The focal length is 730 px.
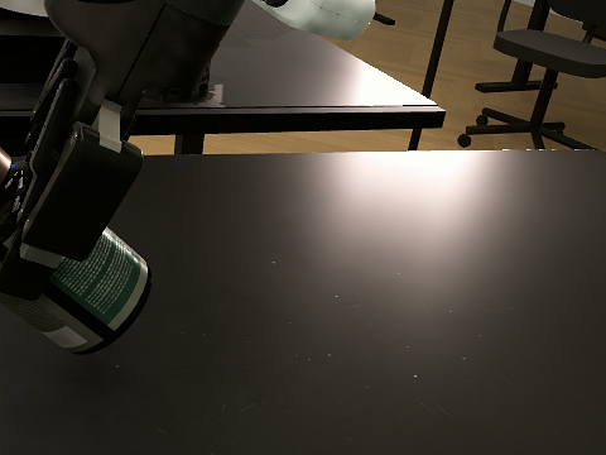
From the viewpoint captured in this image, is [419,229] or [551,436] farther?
[419,229]

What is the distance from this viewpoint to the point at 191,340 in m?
0.462

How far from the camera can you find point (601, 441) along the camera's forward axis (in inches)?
17.29

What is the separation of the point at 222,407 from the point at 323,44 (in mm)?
827

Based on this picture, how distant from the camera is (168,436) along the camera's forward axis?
1.268 ft

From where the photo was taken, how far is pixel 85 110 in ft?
0.984

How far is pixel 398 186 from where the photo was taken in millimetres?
737

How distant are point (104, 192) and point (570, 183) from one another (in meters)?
0.655

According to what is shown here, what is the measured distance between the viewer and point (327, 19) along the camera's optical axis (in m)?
0.270

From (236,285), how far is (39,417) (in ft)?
0.589

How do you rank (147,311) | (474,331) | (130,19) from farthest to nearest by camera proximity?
1. (474,331)
2. (147,311)
3. (130,19)

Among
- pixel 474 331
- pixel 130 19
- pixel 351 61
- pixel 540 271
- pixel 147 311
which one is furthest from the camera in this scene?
pixel 351 61

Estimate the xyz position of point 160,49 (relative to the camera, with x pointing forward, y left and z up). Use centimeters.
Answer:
(29.8, 5.8, 7.2)

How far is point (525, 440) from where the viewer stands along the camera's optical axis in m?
0.429

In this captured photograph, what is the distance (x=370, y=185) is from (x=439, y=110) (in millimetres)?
255

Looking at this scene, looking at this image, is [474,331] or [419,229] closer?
[474,331]

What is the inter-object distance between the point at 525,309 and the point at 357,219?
0.552ft

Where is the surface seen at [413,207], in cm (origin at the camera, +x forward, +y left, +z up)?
(69.6, -10.5, 1.9)

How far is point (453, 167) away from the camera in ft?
2.658

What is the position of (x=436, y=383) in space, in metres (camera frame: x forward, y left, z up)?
(0.463, -0.084, -0.099)

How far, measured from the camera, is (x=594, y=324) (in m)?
0.559

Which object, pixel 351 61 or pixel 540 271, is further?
pixel 351 61

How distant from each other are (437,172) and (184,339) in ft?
1.359
